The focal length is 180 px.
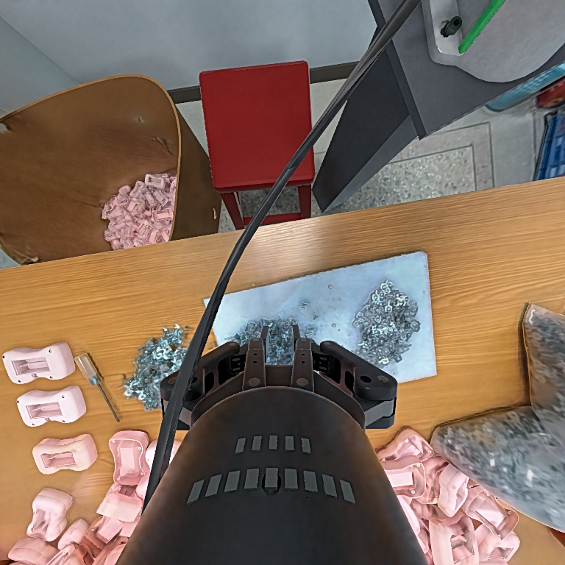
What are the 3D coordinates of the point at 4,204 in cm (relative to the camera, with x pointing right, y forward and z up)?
(-90.1, 58.6, 25.1)

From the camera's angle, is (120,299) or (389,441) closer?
(120,299)

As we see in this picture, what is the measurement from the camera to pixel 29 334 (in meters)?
0.27

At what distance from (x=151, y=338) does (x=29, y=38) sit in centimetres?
112.5

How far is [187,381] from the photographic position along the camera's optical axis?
0.08 metres

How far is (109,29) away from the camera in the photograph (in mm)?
591

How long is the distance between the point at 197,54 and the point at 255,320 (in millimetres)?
1062

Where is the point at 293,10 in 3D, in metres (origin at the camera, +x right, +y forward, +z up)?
(0.038, 0.603, 0.904)

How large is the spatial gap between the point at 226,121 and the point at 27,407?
68.8 cm

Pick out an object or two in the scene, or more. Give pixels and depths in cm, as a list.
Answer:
- light blue mat [407,280]: 24.9 cm
- pink plastic case [45,402]: 27.1 cm

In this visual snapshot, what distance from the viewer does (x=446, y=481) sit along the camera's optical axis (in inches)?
10.22

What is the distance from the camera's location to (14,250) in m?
0.57

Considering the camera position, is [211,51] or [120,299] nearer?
[120,299]

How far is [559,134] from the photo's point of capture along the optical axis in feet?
2.74

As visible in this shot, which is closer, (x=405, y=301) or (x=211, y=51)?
(x=405, y=301)

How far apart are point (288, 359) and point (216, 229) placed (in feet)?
2.81

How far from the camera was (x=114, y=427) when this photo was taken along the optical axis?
0.30 m

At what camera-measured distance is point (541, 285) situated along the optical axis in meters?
0.26
